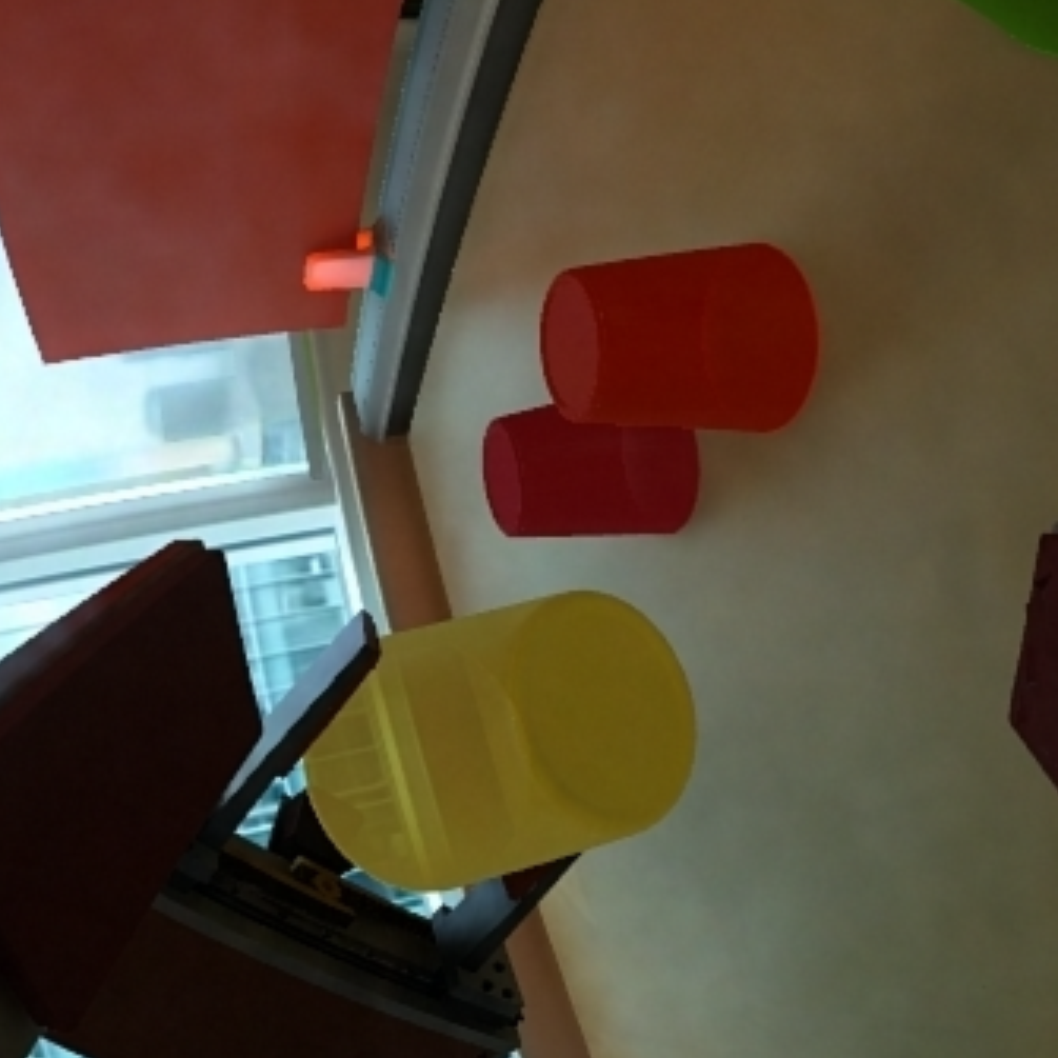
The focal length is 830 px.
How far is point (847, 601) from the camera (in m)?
0.30
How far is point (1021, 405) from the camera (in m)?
0.21
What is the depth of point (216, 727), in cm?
7.0
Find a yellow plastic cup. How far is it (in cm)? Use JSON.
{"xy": [582, 753], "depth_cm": 16.4}
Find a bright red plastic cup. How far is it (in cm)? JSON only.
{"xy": [718, 323], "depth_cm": 27.0}
